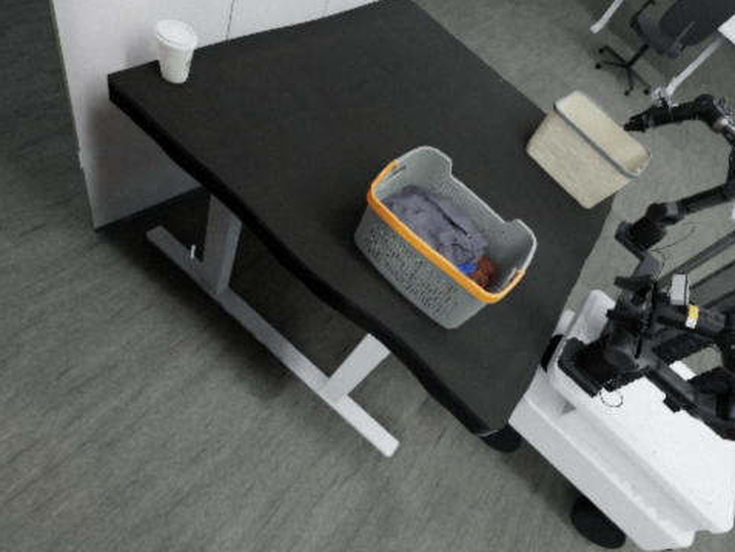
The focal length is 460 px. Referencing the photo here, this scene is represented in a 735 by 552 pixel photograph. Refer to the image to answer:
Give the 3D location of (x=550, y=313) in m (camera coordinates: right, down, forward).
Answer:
(0.502, 0.104, 1.208)

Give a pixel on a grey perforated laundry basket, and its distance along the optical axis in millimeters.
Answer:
[469, 304], 959 millimeters

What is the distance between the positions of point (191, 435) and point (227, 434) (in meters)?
0.097

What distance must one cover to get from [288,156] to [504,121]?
840 mm

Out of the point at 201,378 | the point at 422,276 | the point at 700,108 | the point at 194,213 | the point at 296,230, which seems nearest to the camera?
the point at 422,276

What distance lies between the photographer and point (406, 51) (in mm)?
1573

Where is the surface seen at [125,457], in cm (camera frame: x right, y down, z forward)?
(-65.7, 49.8, 144.7)

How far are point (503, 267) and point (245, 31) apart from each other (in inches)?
40.28

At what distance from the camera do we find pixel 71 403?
147.2 cm

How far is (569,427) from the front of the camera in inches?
56.57

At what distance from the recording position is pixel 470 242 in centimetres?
110.2

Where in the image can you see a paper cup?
(179, 65)

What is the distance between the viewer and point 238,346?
5.521 ft

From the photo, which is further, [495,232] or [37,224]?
[37,224]

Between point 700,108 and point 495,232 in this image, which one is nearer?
point 495,232

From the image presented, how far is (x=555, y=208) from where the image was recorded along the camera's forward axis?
4.711 feet

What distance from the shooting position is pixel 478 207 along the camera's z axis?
1.105m

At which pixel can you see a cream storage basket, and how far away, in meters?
[590, 154], 1.362 meters

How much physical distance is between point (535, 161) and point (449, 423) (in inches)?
40.69

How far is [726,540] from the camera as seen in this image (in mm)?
1916
